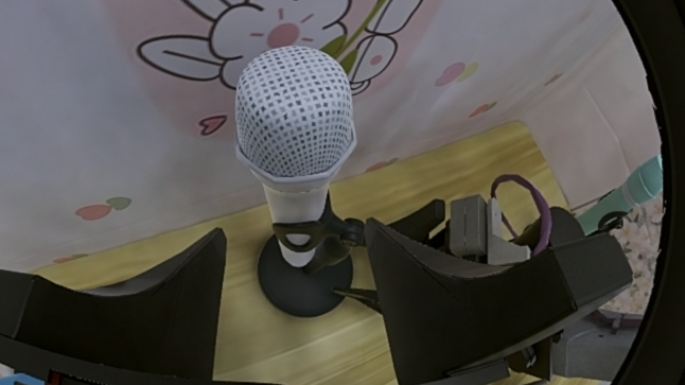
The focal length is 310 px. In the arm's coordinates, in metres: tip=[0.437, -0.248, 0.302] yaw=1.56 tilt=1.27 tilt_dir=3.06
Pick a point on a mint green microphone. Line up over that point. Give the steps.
Mint green microphone: at (635, 192)
Spot straight below the gripper: (264, 277)
Offset right in the picture: about 0.412 m
Offset up in the picture: about 0.012 m
Picture right, in the arm's axes = (cos(yaw), sin(yaw)) = (cos(1.56), sin(1.56)) = (0.011, 1.000)
Picture up, in the arm's axes = (-sin(yaw), cos(yaw)) = (-1.000, 0.011)
Move = offset right * picture right + offset up * picture up = 0.412 * (0.011, 1.000) + 0.012 * (-1.000, 0.011) = (-0.007, 0.412) m
New position = tip + move = (0.437, -0.248) + (-0.007, 0.412) = (0.430, 0.164) m
Distance to move = sqrt((-0.007)^2 + 0.412^2) = 0.412 m
Lined up before moving (within 0.02 m)? 0.412 >= 0.02, so no
